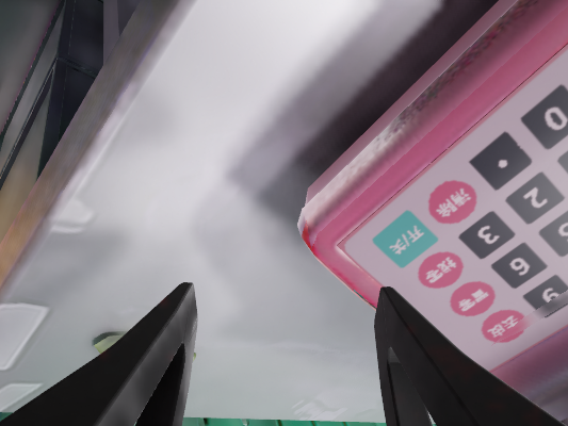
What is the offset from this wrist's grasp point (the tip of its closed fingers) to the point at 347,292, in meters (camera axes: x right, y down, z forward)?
(0.037, 0.023, 0.143)

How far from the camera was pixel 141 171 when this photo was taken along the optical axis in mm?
157

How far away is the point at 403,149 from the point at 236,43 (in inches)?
2.37

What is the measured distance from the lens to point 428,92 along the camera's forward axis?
0.13 m

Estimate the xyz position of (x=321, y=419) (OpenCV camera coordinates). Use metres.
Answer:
(0.034, 0.189, 0.402)

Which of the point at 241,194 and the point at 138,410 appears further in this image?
the point at 241,194

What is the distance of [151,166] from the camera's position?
0.515 feet

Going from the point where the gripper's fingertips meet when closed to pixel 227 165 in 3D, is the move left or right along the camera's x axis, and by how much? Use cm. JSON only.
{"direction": "left", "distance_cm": 2.2}

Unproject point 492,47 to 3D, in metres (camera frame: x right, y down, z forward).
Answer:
(0.055, -0.044, 0.116)

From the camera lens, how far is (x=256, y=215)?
0.19m

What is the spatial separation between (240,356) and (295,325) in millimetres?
41

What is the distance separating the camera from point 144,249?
185mm

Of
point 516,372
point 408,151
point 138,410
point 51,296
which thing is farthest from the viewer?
point 51,296

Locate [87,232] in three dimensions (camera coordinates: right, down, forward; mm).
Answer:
(-76, 8, 170)

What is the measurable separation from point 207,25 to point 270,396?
283mm

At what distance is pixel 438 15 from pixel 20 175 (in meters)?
0.58

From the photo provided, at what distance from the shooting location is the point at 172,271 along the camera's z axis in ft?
0.66

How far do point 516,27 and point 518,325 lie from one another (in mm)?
97

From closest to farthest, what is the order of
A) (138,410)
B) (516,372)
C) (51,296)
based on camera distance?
(138,410) → (516,372) → (51,296)

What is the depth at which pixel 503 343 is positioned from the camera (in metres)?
0.15

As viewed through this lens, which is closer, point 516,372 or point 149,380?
point 149,380

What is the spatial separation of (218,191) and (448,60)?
0.309 ft

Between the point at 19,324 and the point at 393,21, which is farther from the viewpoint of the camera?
the point at 19,324

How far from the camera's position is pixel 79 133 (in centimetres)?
16.0

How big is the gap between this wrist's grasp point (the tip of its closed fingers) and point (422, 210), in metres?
0.05

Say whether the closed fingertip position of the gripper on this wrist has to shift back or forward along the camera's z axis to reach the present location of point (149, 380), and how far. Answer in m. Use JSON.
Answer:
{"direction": "back", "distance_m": 0.036}

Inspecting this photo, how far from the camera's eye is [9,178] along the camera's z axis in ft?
2.18
